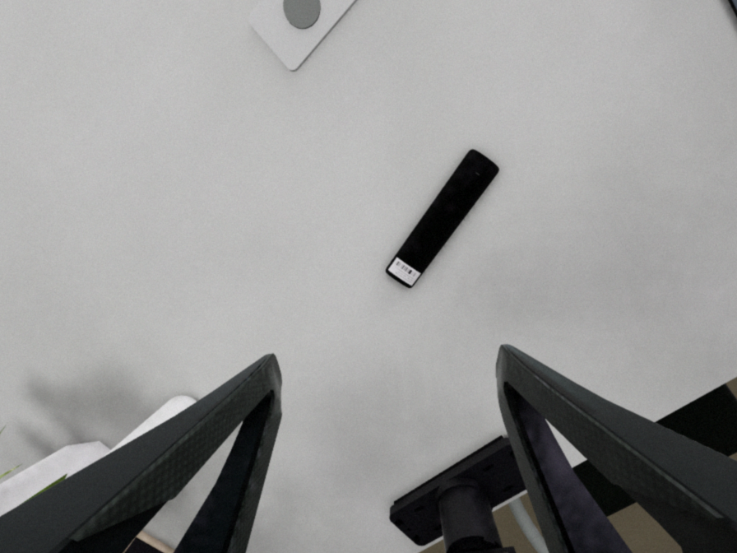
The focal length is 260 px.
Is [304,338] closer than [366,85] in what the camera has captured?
No

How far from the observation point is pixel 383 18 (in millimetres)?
231

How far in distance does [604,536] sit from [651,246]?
317mm

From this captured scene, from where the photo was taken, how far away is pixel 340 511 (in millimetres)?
393

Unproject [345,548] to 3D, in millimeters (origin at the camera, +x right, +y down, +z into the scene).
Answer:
(-30, 407, 411)

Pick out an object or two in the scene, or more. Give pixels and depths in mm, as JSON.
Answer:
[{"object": "black remote control", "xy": [475, 171], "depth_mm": 243}]

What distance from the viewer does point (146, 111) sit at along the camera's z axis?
27.7 cm

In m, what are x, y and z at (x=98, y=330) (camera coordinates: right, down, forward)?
(-0.339, 0.067, 0.355)

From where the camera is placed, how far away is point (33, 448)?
42.3 cm

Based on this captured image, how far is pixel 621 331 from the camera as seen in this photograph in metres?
0.28

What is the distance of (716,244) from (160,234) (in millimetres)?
589

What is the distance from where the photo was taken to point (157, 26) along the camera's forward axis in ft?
0.84

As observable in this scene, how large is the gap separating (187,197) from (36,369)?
13.21 inches

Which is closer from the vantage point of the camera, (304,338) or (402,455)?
(304,338)

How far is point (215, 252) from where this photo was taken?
30.9cm

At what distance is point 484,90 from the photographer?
0.775ft

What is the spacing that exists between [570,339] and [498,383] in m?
0.27

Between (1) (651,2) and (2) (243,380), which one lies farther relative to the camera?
(1) (651,2)
